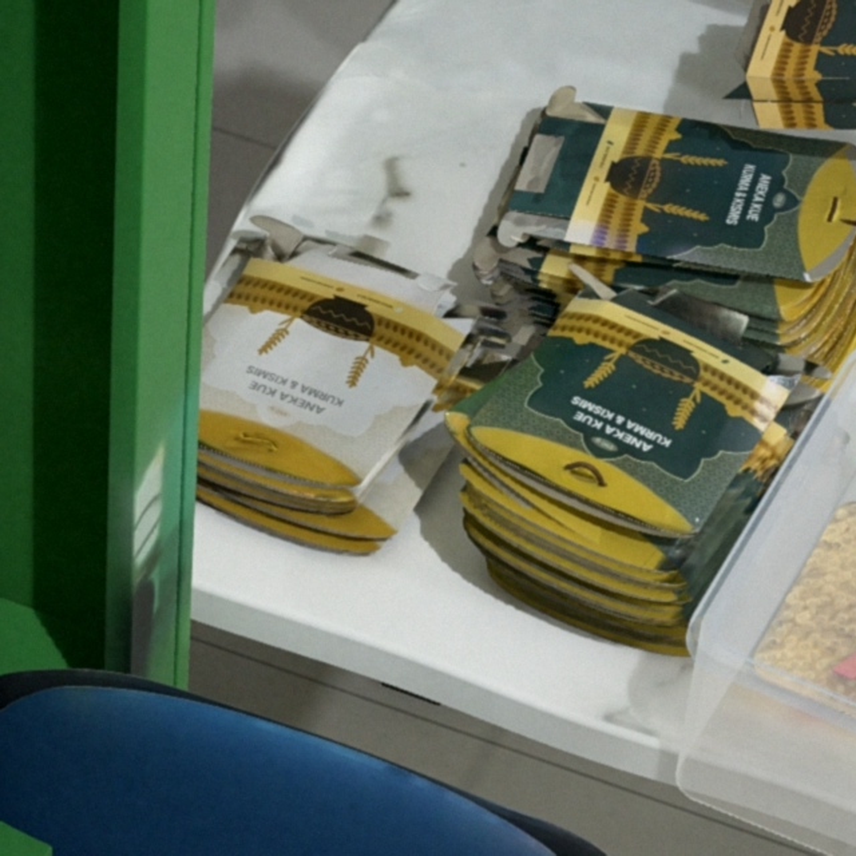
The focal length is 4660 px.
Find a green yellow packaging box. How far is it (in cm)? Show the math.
Position in the image: (645, 442)
Opposite edges: (541, 341), (742, 465)
Size in pixels = sqrt((742 - 541)^2 + (465 - 341)^2) = 236 px
True size: about 15.4 cm
Depth = focal length * true size / size in pixels = 4660 * 15.4 / 236 = 304.1 cm
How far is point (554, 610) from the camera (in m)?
2.91
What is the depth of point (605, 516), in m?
2.82
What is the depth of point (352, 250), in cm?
308.2
